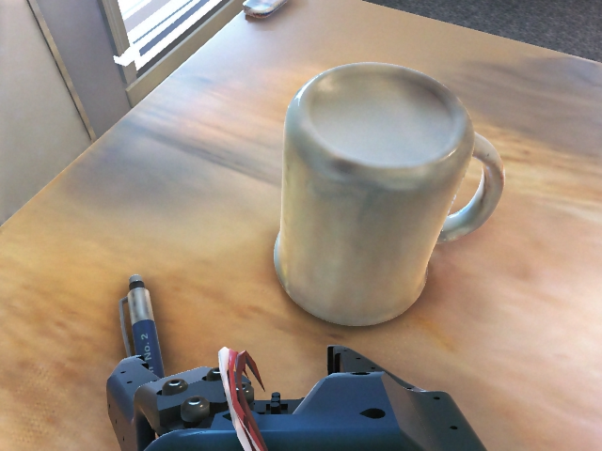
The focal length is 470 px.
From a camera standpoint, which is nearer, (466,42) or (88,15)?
(466,42)

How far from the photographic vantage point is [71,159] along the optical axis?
46.01 inches

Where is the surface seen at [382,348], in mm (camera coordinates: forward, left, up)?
(218, -38, -57)

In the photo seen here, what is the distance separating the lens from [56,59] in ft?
3.37

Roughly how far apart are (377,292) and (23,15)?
1034 mm

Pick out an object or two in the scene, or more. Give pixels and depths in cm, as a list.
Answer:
- mug (395, 163): 15.7 cm
- mechanical pencil (147, 322): 21.0 cm

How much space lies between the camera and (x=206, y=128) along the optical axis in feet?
1.01

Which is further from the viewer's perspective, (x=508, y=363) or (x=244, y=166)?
(x=244, y=166)

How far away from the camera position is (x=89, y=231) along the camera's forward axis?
25.3 centimetres

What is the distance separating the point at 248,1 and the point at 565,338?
1.133 feet

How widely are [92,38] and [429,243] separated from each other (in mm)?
1214

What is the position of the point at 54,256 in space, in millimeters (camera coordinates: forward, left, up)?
(242, 128, -16)

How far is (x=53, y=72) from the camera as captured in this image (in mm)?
1037

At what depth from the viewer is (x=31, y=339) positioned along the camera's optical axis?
21.4cm

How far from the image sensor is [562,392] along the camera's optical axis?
208 millimetres

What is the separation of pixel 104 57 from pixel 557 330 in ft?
4.18

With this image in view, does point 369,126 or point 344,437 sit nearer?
point 344,437

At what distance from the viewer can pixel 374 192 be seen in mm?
154
